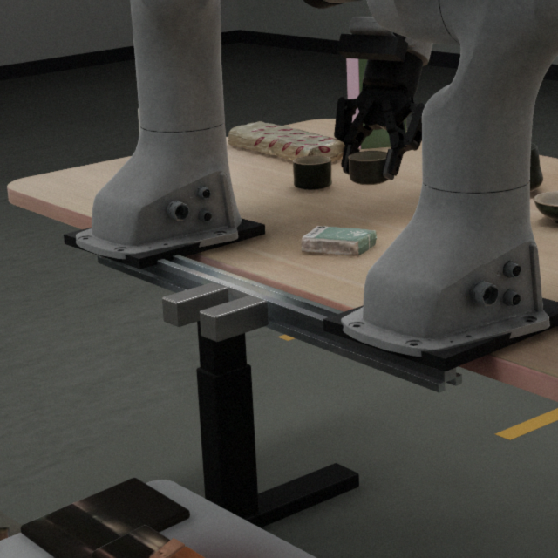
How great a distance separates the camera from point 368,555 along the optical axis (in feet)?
7.734

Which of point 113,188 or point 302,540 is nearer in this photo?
point 113,188

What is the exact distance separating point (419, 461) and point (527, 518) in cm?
30.6

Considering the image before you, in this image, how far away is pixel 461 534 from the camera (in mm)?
2413

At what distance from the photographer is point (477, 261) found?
1.334m

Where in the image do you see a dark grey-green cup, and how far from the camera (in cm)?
(365, 166), 178.8 cm

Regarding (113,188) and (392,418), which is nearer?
(113,188)

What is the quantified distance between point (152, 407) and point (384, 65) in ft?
4.683

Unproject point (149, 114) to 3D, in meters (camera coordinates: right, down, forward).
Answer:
(-0.164, -0.209, 1.711)

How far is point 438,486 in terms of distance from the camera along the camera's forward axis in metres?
2.597

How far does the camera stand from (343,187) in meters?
2.009

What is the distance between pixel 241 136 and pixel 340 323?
94.3 centimetres

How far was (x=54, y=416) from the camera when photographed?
9.872 ft

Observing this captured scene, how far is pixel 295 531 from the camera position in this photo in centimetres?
245.3

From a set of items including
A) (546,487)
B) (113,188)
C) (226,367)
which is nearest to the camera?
(113,188)

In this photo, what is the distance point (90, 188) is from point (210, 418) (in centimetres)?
51.9

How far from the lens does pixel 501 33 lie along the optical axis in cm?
126.2

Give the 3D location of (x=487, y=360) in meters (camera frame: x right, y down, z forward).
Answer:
(0.207, 0.081, 1.335)
